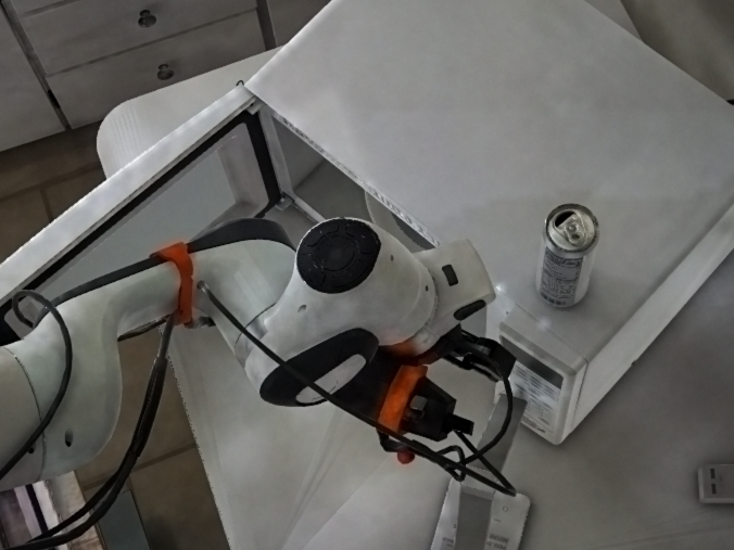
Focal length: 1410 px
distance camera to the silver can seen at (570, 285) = 1.48 metres
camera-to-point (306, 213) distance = 1.93 metres
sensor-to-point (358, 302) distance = 1.16 metres
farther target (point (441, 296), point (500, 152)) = point (500, 152)
